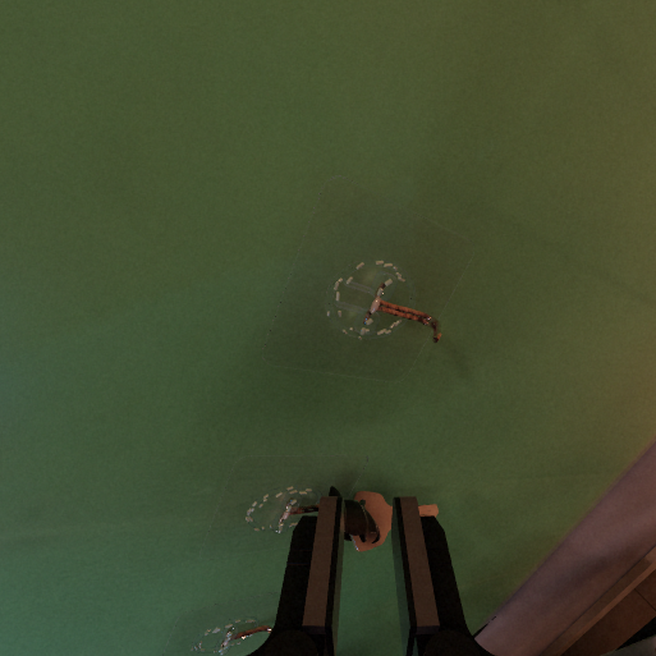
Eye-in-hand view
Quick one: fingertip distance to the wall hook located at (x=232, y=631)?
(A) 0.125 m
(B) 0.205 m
A
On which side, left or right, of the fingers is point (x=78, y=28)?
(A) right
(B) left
B
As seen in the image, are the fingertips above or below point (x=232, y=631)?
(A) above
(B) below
A
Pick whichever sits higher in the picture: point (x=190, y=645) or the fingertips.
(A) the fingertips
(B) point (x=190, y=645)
A
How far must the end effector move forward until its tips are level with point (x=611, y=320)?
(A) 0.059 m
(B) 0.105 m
B
